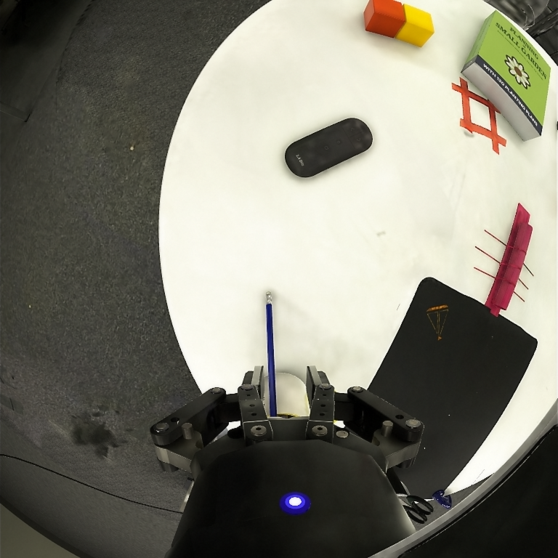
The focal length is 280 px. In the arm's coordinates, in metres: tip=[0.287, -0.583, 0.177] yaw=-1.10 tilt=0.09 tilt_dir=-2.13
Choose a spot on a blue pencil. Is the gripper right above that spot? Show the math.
Blue pencil: pixel (269, 349)
Spot straight below the gripper: (277, 321)
Error right in the image ~ -0.011 m
Error up in the image ~ -0.016 m
Image right, in the arm's axes = (cos(yaw), sin(yaw)) = (cos(-1.10), sin(-1.10)) = (0.454, -0.891)
Image up, in the arm's axes = (-sin(yaw), cos(yaw)) = (0.891, 0.454)
Move = error right * image right + error up * image up = -0.011 * (0.454, -0.891) + (-0.016) * (0.891, 0.454) = (-0.019, 0.003) m
Goal = tip + move = (0.287, -0.583) + (-0.019, 0.003) = (0.268, -0.580) m
Distance to move = sqrt((-0.019)**2 + 0.003**2) = 0.019 m
Lined up (within 0.02 m)? 0.019 < 0.02, so yes
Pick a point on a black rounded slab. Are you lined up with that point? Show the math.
Black rounded slab: pixel (323, 143)
Spot straight below the gripper: (277, 321)
Error right in the image ~ 0.058 m
Error up in the image ~ 0.225 m
Image right, in the arm's axes = (cos(yaw), sin(yaw)) = (cos(-1.10), sin(-1.10)) = (0.454, -0.891)
Image up, in the arm's axes = (-sin(yaw), cos(yaw)) = (0.891, 0.454)
Move = error right * image right + error up * image up = 0.058 * (0.454, -0.891) + 0.225 * (0.891, 0.454) = (0.227, 0.050) m
Goal = tip + move = (0.287, -0.583) + (0.227, 0.050) = (0.514, -0.533) m
Distance to move = sqrt(0.227**2 + 0.050**2) = 0.232 m
Lined up (within 0.02 m)? 0.232 >= 0.02, so no
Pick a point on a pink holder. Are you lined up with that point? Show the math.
Pink holder: pixel (514, 270)
Spot straight below the gripper: (277, 321)
Error right in the image ~ 0.379 m
Error up in the image ~ 0.068 m
Image right, in the arm's axes = (cos(yaw), sin(yaw)) = (cos(-1.10), sin(-1.10)) = (0.454, -0.891)
Image up, in the arm's axes = (-sin(yaw), cos(yaw)) = (0.891, 0.454)
Move = error right * image right + error up * image up = 0.379 * (0.454, -0.891) + 0.068 * (0.891, 0.454) = (0.233, -0.307) m
Goal = tip + move = (0.287, -0.583) + (0.233, -0.307) = (0.520, -0.890) m
Distance to move = sqrt(0.233**2 + (-0.307)**2) = 0.385 m
Lined up (within 0.02 m)? 0.385 >= 0.02, so no
